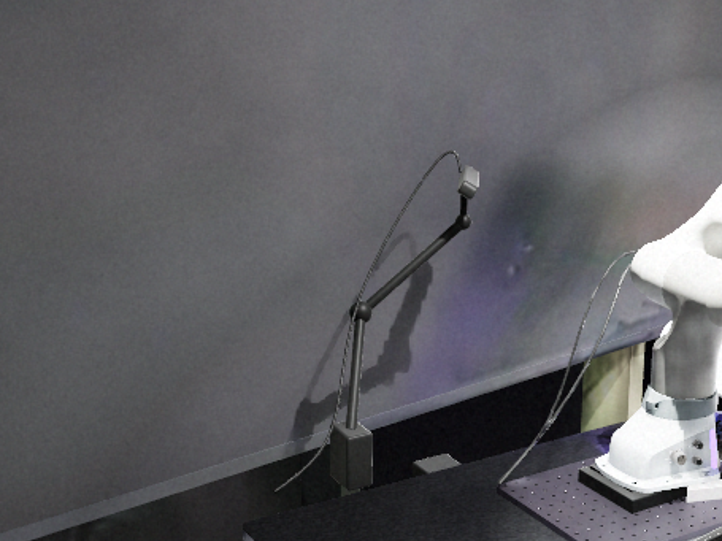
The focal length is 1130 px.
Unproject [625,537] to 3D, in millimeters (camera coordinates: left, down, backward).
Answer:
(-431, 434, -1830)

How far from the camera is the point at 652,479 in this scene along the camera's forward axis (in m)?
1.94

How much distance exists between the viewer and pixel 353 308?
7.502ft

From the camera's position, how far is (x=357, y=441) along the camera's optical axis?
214.4 centimetres

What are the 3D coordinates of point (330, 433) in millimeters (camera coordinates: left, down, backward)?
(57, 312, -2142)

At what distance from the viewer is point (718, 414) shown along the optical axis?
2.19m

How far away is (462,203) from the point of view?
2.31 metres

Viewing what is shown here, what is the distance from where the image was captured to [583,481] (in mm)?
2009

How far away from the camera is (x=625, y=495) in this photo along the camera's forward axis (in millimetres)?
1913

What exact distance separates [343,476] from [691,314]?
0.73 m

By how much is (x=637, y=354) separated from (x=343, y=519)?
153.0 centimetres

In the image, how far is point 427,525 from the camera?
6.260 ft

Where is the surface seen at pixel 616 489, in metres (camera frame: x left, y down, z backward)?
(-0.439, 0.377, -1.936)

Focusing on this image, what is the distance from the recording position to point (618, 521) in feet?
6.17
